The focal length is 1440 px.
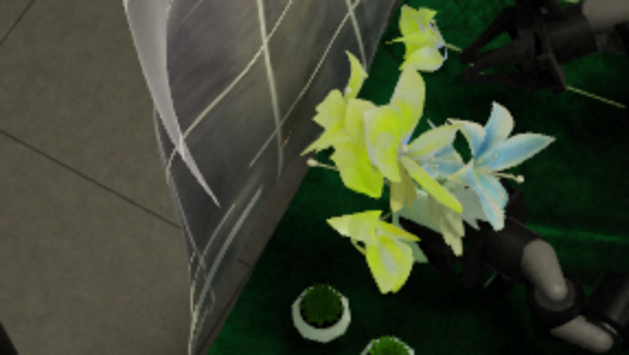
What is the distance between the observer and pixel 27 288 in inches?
93.91

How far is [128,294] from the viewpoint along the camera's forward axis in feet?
7.82

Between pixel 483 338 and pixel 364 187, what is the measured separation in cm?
32.5

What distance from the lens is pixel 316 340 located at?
158.5 cm

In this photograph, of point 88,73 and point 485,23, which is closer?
point 485,23

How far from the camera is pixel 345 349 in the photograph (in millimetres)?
1582

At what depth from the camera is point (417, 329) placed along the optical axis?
1593mm

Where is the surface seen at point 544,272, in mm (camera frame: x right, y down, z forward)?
(229, 95, 1422)

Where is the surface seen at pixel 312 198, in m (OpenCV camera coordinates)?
(-0.002, 0.024, 1.656)

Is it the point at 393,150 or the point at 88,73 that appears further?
the point at 88,73

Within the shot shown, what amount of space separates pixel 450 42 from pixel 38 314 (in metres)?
0.96

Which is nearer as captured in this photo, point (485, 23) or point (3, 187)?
point (485, 23)

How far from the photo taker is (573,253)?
1636 mm

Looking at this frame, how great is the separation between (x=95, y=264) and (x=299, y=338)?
35.06 inches

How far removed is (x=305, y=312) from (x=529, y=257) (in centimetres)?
25.4

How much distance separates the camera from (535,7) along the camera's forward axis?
1432 mm

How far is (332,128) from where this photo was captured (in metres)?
1.33
